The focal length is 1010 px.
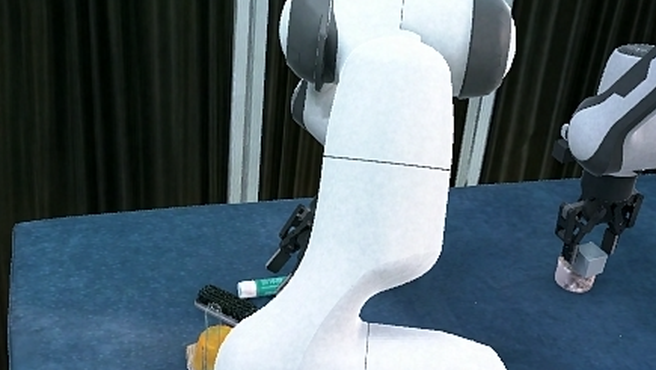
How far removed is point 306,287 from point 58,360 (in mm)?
630

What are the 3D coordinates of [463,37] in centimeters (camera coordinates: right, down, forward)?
(12.1, -13.2, 90.7)

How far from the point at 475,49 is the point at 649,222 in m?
0.961

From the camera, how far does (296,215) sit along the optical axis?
1.505 metres

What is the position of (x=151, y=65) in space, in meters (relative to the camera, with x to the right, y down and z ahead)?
(-0.300, -0.203, 1.713)

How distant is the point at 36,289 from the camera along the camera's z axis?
146.7cm

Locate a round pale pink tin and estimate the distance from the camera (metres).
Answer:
(587, 284), 1.564 metres

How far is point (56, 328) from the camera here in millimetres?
1400

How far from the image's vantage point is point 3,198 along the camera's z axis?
5.857ft

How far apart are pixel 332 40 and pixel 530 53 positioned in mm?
1307

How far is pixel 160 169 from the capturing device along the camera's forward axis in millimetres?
1833

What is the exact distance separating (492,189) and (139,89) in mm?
643

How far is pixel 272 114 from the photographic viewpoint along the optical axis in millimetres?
1849

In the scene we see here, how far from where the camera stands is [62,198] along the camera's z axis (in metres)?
1.816

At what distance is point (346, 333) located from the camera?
32.88 inches

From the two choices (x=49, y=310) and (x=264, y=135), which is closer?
(x=49, y=310)

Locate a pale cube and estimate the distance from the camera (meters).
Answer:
(590,254), 1.531 meters

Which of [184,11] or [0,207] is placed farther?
[0,207]

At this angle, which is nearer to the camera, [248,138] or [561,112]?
[248,138]
